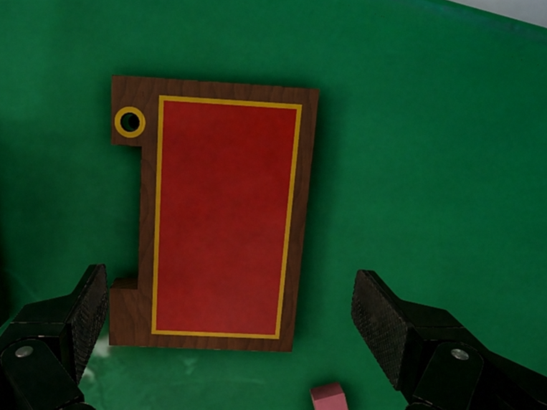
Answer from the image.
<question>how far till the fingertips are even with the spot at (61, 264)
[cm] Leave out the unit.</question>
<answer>4.0</answer>
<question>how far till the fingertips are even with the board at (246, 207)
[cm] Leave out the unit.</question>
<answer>3.0</answer>
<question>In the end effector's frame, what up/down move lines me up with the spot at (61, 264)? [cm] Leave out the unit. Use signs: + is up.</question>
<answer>-1.6</answer>
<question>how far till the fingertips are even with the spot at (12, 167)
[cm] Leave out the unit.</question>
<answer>4.6</answer>
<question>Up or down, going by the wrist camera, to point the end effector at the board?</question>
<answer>up</answer>
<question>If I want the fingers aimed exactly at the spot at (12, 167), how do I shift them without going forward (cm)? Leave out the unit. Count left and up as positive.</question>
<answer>(9.9, 3.2)</answer>
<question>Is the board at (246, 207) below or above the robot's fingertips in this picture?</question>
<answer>above</answer>
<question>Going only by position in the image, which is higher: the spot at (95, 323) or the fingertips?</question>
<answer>the fingertips</answer>
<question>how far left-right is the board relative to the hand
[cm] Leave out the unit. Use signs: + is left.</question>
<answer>-0.9</answer>
